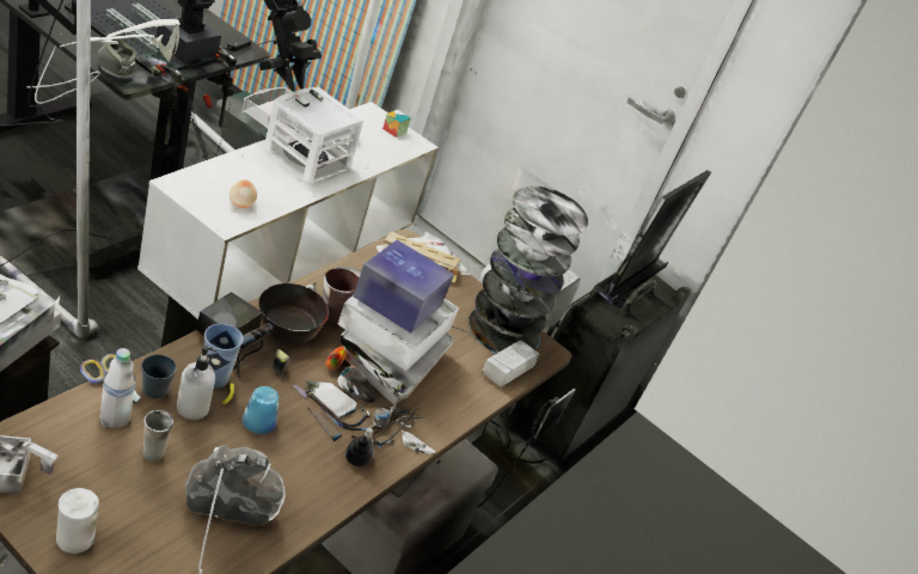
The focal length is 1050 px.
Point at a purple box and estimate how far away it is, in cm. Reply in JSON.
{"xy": [423, 285], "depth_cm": 250.3}
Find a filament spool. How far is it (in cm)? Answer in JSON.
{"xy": [515, 250], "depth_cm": 268.0}
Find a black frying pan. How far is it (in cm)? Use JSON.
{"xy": [292, 317], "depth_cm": 265.0}
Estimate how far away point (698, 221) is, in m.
3.45
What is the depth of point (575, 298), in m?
4.05
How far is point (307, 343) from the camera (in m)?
2.60
